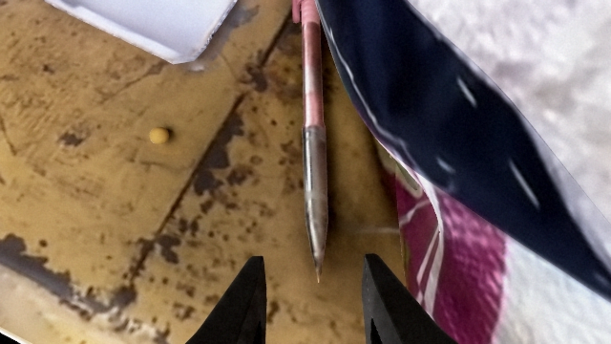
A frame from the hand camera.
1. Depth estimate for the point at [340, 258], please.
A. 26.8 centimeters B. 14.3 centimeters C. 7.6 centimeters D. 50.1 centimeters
B
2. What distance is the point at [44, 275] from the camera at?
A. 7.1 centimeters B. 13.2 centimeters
B
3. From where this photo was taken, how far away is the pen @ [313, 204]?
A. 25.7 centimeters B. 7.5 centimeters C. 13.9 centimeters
C
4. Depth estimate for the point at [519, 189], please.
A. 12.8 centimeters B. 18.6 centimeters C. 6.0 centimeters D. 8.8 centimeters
D
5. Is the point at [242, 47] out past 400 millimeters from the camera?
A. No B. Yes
A
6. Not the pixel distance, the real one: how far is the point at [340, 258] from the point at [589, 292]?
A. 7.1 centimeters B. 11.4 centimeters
A
